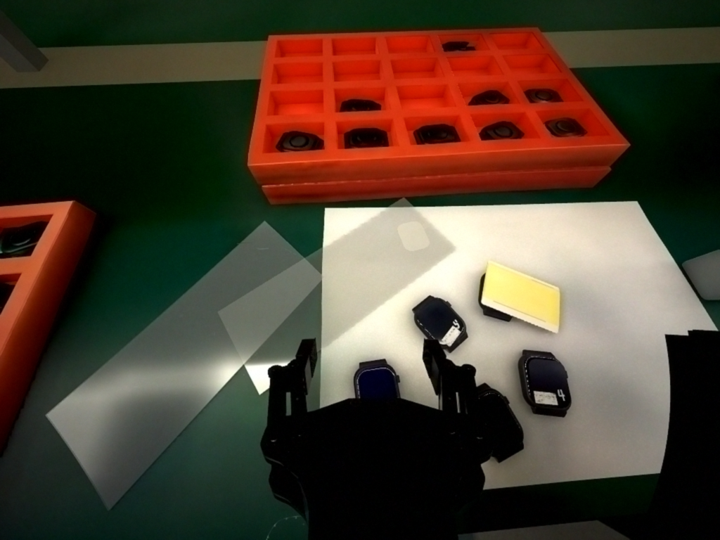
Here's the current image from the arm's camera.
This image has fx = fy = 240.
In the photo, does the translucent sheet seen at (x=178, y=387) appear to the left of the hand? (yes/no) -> Yes
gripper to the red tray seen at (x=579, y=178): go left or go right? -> right
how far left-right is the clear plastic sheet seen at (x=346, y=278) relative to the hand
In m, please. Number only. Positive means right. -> -0.023
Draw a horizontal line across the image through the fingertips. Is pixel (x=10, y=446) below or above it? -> Below
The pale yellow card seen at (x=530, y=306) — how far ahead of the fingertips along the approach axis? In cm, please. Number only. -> 8.7
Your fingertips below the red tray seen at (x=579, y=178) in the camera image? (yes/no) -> Yes
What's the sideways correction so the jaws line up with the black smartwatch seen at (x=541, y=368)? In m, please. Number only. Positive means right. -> 0.166
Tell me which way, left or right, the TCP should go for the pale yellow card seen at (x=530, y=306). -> right
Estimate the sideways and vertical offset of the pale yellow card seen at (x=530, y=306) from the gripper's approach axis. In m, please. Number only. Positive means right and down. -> (0.171, 0.019)
